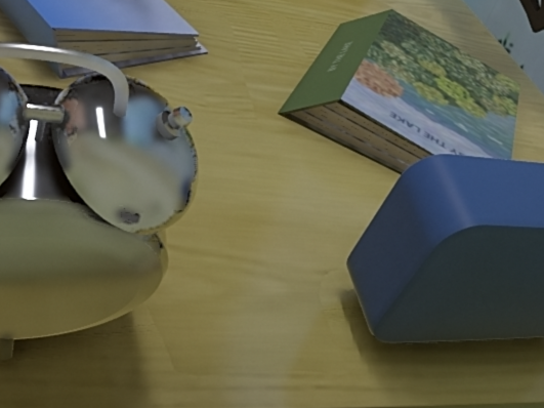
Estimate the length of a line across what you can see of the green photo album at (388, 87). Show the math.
Physical size ≈ 16.7 cm
Edge pixels: (318, 53), (512, 149)
Size in pixels = √((512 − 318)² + (149 − 53)²) = 216 px
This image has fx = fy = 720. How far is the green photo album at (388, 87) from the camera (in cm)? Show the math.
Depth = focal length × physical size ÷ size in pixels = 720 × 16.7 ÷ 216 = 55.7 cm
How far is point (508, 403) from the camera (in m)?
0.372
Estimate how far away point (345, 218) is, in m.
0.441
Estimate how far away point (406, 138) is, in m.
0.481
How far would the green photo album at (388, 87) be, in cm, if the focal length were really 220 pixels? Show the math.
Depth = focal length × physical size ÷ size in pixels = 220 × 16.7 ÷ 216 = 17.0 cm
